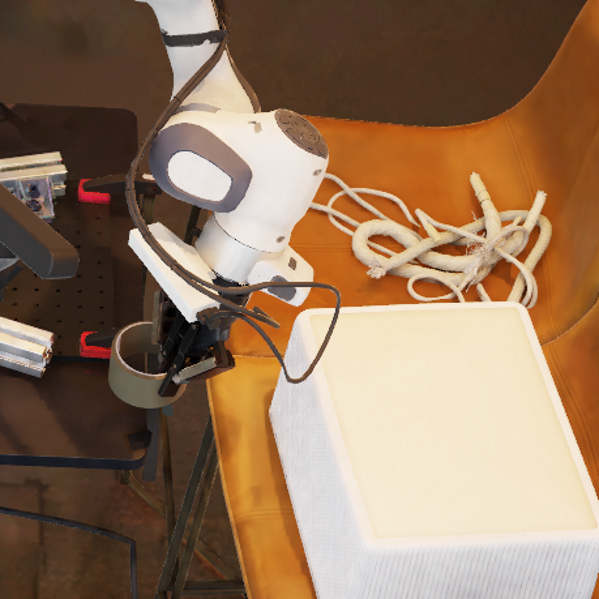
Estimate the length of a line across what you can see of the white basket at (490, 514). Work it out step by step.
Real span ≈ 33.6 cm
Opposite edges: (287, 485), (584, 463)
Span in pixels = sqrt((584 - 287)^2 + (485 - 463)^2) = 298 px
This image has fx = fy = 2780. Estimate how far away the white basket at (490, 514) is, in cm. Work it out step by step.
Depth = focal length * real span / span in pixels = 2780 * 33.6 / 298 = 313.4 cm
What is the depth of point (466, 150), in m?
3.589
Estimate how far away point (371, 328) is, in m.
3.111
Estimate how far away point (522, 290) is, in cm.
338.3
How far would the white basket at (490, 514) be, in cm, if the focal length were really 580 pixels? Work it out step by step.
Depth = focal length * real span / span in pixels = 580 * 33.6 / 298 = 65.4 cm
